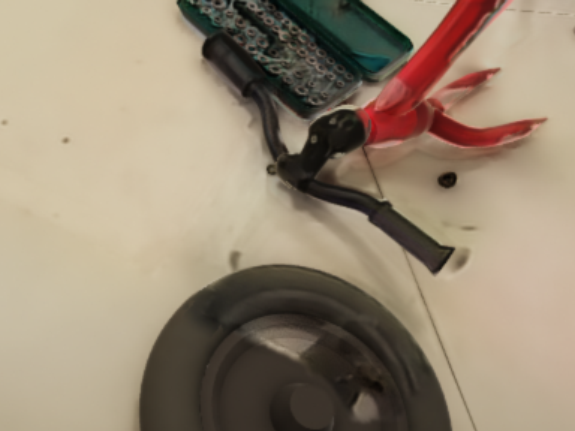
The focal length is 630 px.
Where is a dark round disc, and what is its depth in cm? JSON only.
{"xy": [297, 371], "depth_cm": 58.9}
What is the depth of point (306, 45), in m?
0.838
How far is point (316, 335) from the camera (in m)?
0.606
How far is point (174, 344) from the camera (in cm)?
55.1
